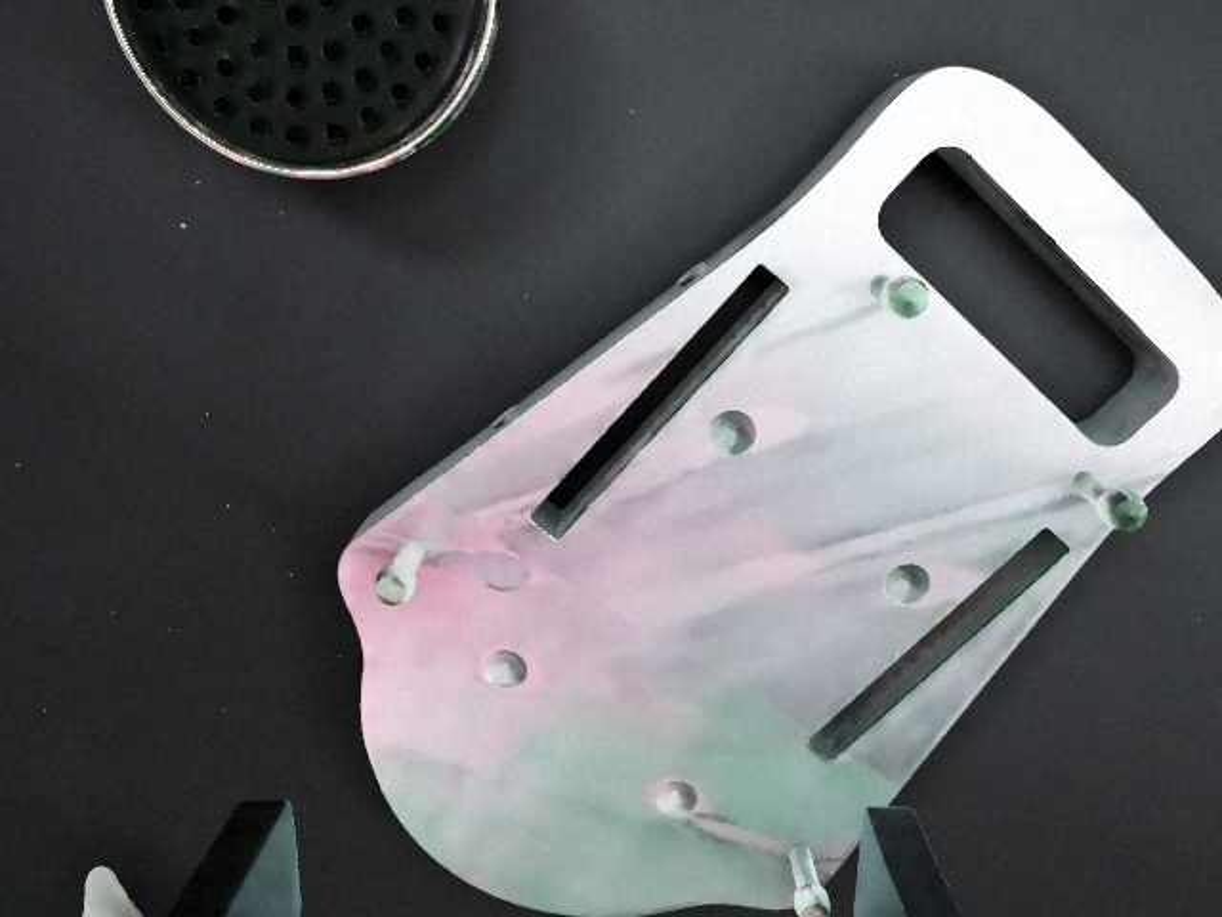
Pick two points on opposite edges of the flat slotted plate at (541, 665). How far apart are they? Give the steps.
Physical size ≈ 28.0 cm
Edge pixels: (429, 853), (1174, 243)
Apparent size = √((1174 − 429)² + (853 − 243)²) = 963 px
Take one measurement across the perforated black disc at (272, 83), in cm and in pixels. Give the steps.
Physical size ≈ 7.1 cm
Edge pixels: (162, 83), (463, 83)
Apparent size = 463 − 162 = 301 px
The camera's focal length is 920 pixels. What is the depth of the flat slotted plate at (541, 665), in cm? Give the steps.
Distance = focal length × physical size ÷ apparent size = 920 × 28.0 ÷ 963 = 26.7 cm
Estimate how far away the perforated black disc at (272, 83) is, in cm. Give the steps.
Distance = focal length × physical size ÷ apparent size = 920 × 7.1 ÷ 301 = 21.7 cm
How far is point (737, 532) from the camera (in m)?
0.263
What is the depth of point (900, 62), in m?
0.245
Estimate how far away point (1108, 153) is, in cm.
25.2
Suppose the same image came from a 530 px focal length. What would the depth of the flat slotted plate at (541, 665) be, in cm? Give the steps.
Distance = focal length × physical size ÷ apparent size = 530 × 28.0 ÷ 963 = 15.4 cm
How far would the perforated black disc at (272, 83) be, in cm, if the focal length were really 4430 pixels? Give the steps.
Distance = focal length × physical size ÷ apparent size = 4430 × 7.1 ÷ 301 = 104.5 cm
